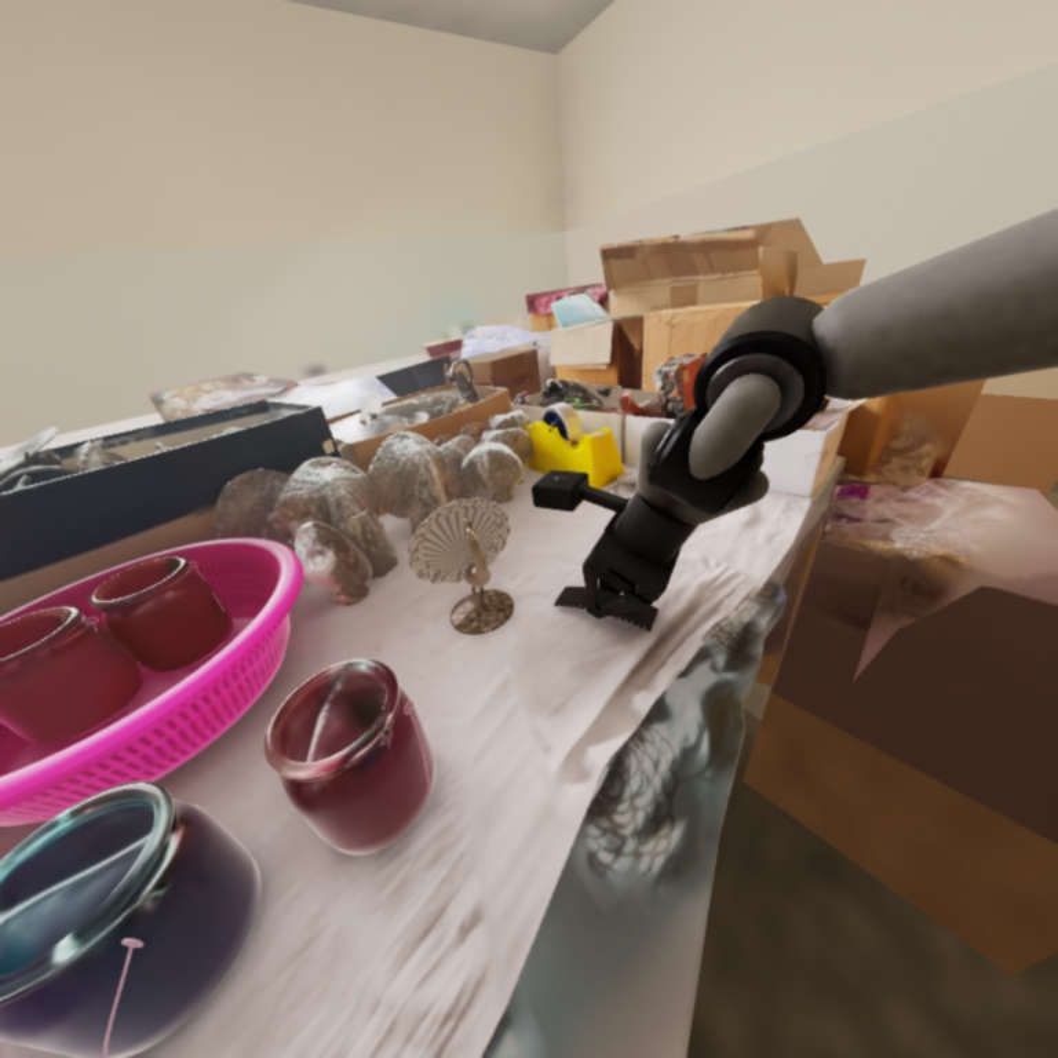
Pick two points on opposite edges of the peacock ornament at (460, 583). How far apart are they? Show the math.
Real size ≈ 14.1 cm
Edge pixels: (457, 500), (462, 633)
Size in pixels = √((462 − 457)² + (633 − 500)²) = 133 px
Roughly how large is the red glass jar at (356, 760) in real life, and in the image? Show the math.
Real size ≈ 11.7 cm
Edge pixels: (303, 680), (405, 833)
Size in pixels = √((405 − 303)² + (833 − 680)²) = 184 px
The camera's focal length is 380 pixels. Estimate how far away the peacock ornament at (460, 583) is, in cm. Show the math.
Distance from the camera = focal length × real size / size in pixels = 380 × 14.1 / 133 = 40.3 cm
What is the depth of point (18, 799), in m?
0.219
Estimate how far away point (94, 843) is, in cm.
20.6
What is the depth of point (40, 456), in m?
0.488
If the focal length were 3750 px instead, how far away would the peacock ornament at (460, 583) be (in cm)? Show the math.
Distance from the camera = focal length × real size / size in pixels = 3750 × 14.1 / 133 = 397.6 cm
